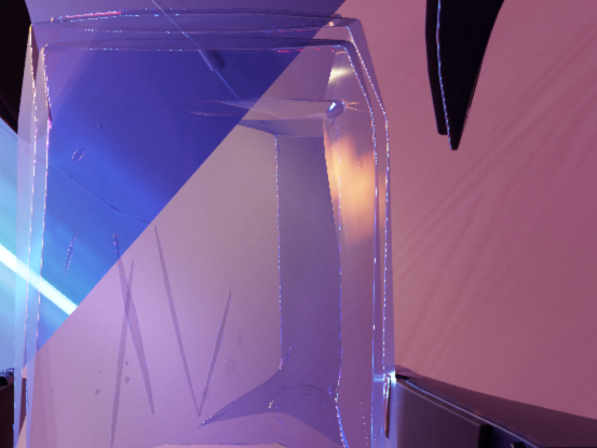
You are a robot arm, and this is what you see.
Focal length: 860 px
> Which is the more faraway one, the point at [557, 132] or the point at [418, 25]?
The point at [418, 25]
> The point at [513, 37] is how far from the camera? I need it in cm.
49.7 centimetres
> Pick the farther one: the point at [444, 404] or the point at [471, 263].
The point at [471, 263]
